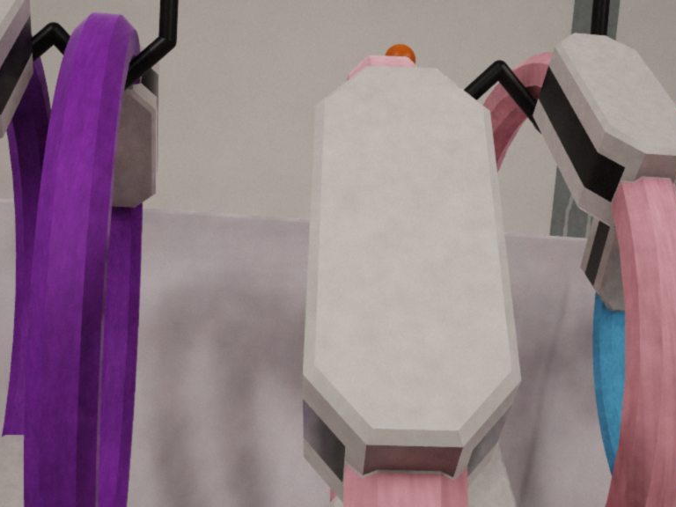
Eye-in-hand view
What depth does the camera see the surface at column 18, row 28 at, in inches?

13.8 in

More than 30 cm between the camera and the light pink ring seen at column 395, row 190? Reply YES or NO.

NO

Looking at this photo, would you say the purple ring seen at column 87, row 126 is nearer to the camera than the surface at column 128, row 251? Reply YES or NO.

YES

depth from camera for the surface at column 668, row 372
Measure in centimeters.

31.3 cm

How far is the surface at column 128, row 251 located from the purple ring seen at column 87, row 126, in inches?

9.2 in

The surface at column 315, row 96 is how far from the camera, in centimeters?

87.5 cm

